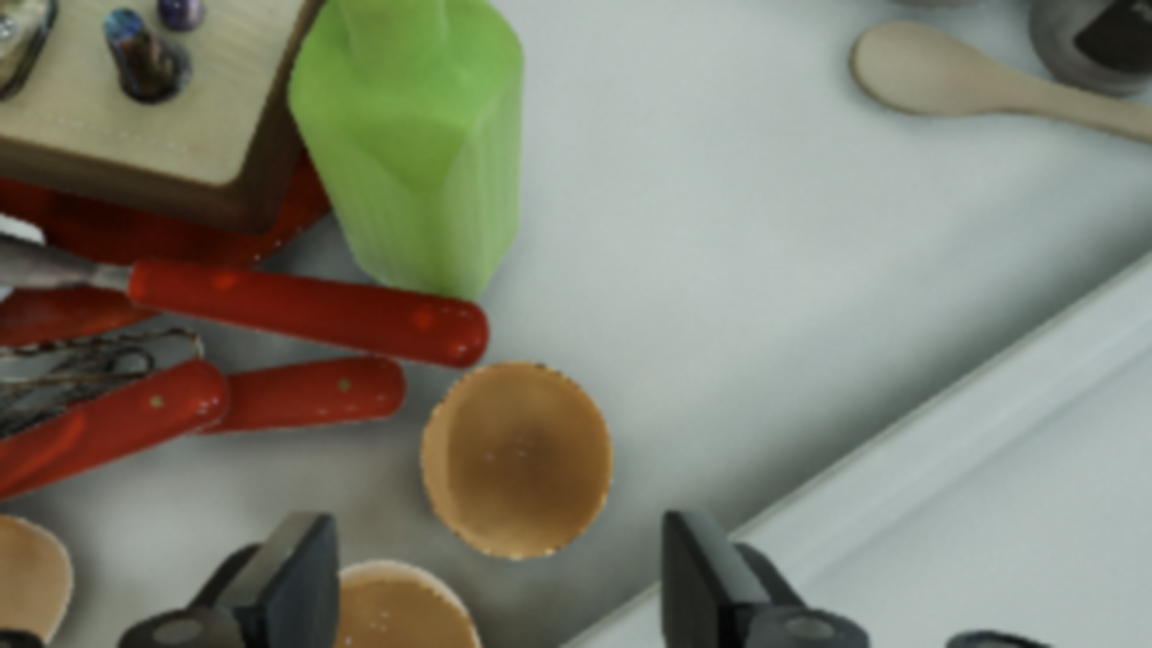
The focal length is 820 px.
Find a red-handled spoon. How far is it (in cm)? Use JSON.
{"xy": [169, 411], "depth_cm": 20.1}
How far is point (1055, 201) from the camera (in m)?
0.24
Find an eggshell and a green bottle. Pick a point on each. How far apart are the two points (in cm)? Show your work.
Eggshell: at (540, 478), depth ~ 21.6 cm
Green bottle: at (393, 117), depth ~ 14.5 cm
Gap in the image plane ~ 8.1 cm
Depth gap = 21.6 - 14.5 = 7.1 cm
Straight-line distance = sqrt(gap in the image plane**2 + depth gap**2) = sqrt(8.1**2 + 7.1**2) = 10.8 cm
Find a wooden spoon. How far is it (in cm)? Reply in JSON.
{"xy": [901, 57], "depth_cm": 24.4}
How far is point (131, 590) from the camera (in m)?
0.21
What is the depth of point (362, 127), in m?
0.15
